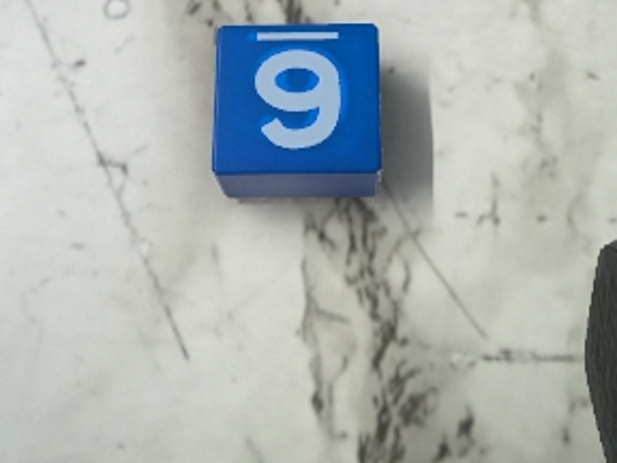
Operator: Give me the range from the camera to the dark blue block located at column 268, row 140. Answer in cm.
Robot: 13.5 cm.
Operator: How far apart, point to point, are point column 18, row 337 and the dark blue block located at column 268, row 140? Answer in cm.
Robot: 5.9 cm.
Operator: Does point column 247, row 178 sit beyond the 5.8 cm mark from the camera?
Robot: Yes.
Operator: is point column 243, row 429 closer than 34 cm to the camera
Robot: Yes.
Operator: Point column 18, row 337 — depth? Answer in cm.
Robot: 14.4 cm.
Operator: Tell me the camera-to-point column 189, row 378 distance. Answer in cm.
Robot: 14.1 cm.
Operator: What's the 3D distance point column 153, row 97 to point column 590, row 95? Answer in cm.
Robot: 8.8 cm.
